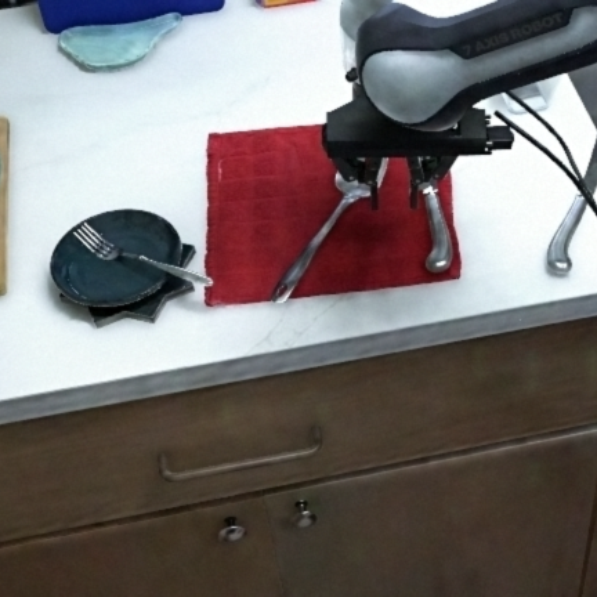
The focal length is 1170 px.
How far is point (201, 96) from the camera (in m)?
1.378
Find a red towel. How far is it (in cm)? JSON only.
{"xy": [274, 183], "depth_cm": 126.6}
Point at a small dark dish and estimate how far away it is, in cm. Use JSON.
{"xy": [67, 268], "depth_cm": 117.1}
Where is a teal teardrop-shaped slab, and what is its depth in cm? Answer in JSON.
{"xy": [120, 43], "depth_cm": 144.4}
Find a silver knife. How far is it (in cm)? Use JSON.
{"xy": [572, 216], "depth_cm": 120.2}
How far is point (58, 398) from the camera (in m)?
1.098
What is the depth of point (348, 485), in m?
1.319
